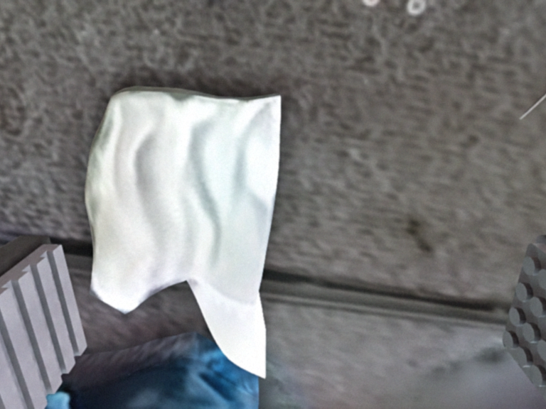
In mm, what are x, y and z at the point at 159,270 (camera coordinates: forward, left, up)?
(157, 48, -28)

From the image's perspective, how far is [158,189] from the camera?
5.60 inches

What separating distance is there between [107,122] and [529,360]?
14.3cm

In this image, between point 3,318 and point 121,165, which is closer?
point 3,318

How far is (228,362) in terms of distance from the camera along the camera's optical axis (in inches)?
7.02

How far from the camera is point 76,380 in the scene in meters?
0.171

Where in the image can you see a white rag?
(163, 165)

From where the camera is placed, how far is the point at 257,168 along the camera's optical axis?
138 millimetres

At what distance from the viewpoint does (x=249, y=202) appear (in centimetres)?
14.2

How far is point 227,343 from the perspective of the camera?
0.485 ft

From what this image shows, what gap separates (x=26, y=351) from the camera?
0.055 meters

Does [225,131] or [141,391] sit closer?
[225,131]

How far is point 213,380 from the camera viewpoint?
0.550ft

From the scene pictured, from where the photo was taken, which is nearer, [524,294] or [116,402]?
[524,294]

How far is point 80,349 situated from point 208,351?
115mm

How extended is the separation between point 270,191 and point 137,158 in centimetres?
5.1

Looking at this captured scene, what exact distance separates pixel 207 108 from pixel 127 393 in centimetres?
12.8

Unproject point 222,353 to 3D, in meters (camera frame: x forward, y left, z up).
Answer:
(0.180, 0.025, -0.072)
